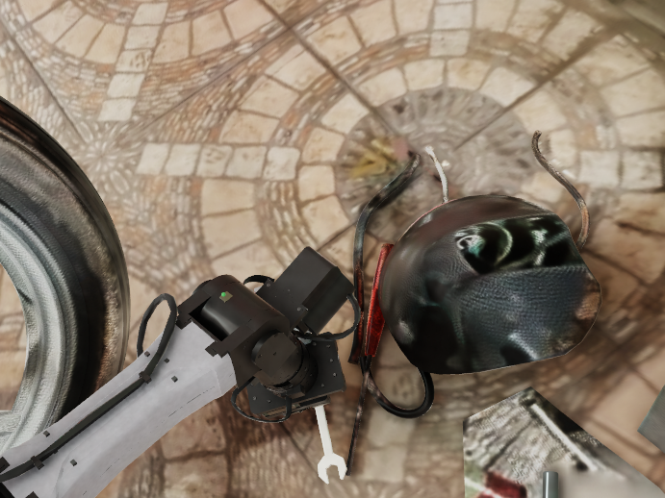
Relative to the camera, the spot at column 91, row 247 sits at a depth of seventy-nine centimetres.
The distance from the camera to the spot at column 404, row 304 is eighty-nine centimetres.
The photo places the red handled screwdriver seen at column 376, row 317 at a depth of ninety-eight centimetres.
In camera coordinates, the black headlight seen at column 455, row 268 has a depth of eighty-four centimetres.
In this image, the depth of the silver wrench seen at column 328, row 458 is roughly eighty-three centimetres.
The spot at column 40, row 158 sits seventy-one centimetres from the camera.
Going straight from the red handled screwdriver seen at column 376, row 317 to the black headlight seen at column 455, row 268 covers seventeen centimetres.
